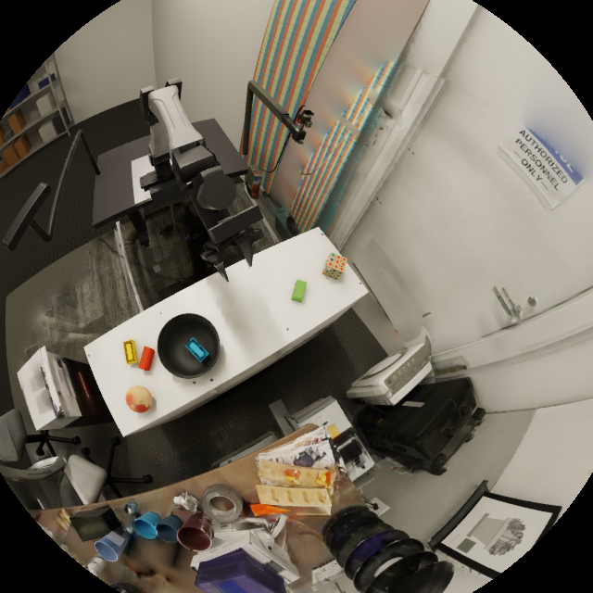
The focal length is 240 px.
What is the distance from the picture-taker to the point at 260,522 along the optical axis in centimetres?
46.5

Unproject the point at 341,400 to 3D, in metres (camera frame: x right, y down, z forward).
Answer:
(0.266, 0.618, 1.299)

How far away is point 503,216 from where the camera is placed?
519mm

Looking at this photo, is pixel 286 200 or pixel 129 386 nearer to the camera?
pixel 129 386

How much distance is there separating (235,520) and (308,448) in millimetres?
327

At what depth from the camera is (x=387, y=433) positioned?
100.6cm

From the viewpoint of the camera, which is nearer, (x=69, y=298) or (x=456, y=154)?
(x=456, y=154)

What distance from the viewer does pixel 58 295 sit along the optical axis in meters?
1.128

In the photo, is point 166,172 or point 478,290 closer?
point 166,172

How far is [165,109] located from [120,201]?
635 millimetres

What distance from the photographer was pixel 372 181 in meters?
0.873

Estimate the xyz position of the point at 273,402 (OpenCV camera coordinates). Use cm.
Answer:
(-12.4, 57.9, 120.4)

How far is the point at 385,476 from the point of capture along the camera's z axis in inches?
38.61

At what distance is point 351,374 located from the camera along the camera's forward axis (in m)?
1.372

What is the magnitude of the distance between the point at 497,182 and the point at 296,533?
49.33 inches

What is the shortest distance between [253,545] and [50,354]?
98.7cm

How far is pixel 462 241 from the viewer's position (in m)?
0.699
